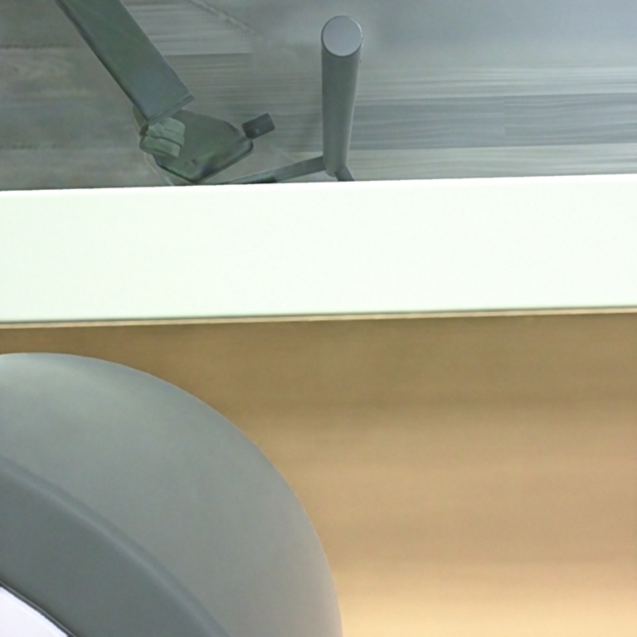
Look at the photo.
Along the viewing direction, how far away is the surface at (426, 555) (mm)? 179
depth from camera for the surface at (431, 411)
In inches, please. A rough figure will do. 7
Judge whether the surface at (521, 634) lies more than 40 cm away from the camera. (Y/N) N.
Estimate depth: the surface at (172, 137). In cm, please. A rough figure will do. 93
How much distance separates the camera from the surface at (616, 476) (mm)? 179
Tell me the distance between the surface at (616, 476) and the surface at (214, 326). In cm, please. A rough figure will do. 10
